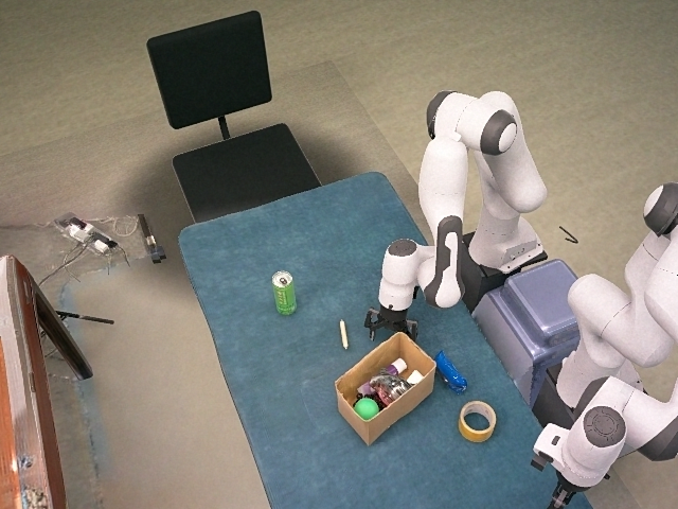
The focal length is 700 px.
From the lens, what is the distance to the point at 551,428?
52.99 inches

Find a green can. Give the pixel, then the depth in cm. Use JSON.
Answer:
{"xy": [283, 302], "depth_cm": 198.5}

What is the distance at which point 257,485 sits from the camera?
8.195 feet

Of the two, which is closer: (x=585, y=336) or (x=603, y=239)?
(x=585, y=336)

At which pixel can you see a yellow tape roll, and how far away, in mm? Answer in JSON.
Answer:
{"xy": [475, 405], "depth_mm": 1803}

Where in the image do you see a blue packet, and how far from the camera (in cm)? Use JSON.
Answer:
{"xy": [443, 363], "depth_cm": 187.6}

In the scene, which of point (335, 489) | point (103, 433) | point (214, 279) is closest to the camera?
point (335, 489)

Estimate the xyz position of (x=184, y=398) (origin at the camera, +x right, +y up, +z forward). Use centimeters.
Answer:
(-59.7, -55.6, 271.7)

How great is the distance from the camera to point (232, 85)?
2.76 m

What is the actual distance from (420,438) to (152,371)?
1378 millimetres

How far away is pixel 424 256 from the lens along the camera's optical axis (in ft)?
5.76

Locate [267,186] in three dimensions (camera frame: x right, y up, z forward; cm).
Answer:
(-28.2, 26.9, 276.4)

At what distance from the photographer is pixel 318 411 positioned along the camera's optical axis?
1852 mm

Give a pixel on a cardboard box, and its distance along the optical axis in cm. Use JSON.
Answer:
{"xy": [406, 349], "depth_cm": 184.2}

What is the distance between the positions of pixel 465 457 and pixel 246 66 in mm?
1708

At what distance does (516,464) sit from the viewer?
174.6 centimetres

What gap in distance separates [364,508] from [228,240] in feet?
3.09

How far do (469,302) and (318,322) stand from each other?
54.4 centimetres

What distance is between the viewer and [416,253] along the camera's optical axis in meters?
1.73

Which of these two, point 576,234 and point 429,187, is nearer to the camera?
point 429,187

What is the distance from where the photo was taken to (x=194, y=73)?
2653 mm
